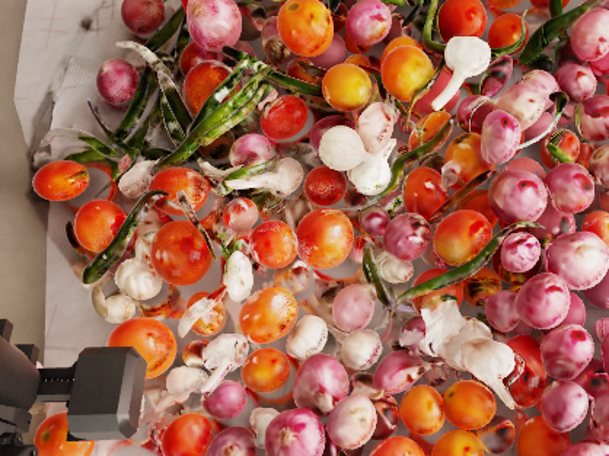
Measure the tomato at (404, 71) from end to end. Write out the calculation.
True size ≈ 4.4 cm
Edge pixels: (387, 90), (422, 51)
Apparent size = √((422 - 387)² + (90 - 51)²) = 52 px
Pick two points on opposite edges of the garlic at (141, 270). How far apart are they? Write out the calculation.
True size ≈ 3.4 cm
Edge pixels: (126, 260), (161, 283)
Apparent size = √((161 - 126)² + (283 - 260)²) = 42 px
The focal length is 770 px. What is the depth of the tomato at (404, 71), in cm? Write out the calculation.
Distance = focal length × true size / apparent size = 770 × 4.4 / 52 = 65.2 cm
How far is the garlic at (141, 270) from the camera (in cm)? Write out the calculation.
Distance = focal length × true size / apparent size = 770 × 3.4 / 42 = 62.3 cm
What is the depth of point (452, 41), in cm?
63.7
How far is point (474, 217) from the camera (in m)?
0.623
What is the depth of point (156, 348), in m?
0.633
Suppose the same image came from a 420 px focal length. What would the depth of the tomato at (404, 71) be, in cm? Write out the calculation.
Distance = focal length × true size / apparent size = 420 × 4.4 / 52 = 35.5 cm
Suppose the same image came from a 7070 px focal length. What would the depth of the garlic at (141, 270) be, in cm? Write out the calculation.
Distance = focal length × true size / apparent size = 7070 × 3.4 / 42 = 572.3 cm
